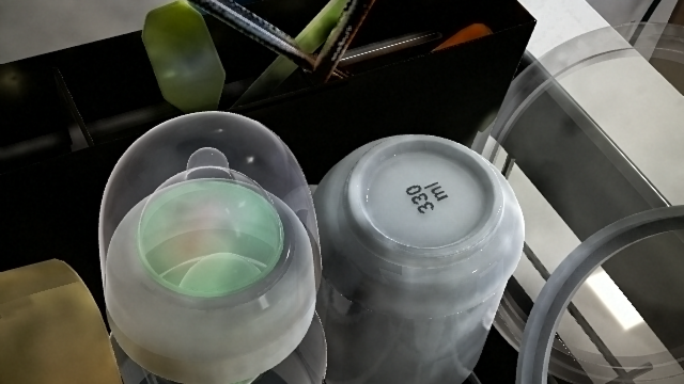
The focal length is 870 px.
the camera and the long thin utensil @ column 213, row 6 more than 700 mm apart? no
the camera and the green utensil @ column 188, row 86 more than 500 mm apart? no
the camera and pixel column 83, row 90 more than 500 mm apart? no
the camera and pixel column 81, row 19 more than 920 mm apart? no
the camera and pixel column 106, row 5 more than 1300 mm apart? no
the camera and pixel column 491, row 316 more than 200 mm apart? yes
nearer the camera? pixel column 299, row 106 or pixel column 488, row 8 pixel column 299, row 106
